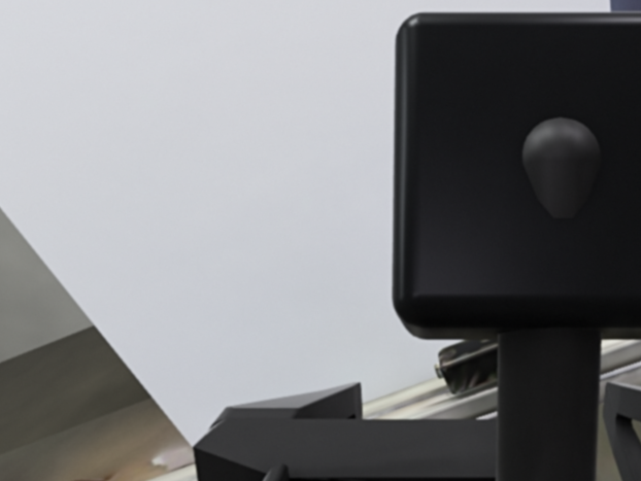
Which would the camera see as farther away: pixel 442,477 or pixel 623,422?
pixel 623,422
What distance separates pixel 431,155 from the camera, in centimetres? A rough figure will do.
7 centimeters
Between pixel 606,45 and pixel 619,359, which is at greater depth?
pixel 619,359
